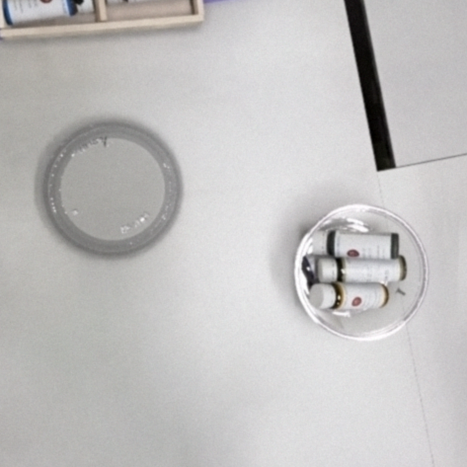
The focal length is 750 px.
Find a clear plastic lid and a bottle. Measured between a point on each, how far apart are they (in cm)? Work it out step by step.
Clear plastic lid: at (108, 201), depth ≈ 68.5 cm
Bottle: at (350, 298), depth ≈ 66.6 cm
Offset across the image ≈ 23.5 cm
Depth offset = 68.5 - 66.6 = 1.9 cm
Total distance = √(offset across the image² + depth offset²) = √(23.5² + 1.9²) = 23.6 cm
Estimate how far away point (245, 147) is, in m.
0.71
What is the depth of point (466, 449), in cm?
73.0
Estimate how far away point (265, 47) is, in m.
0.72
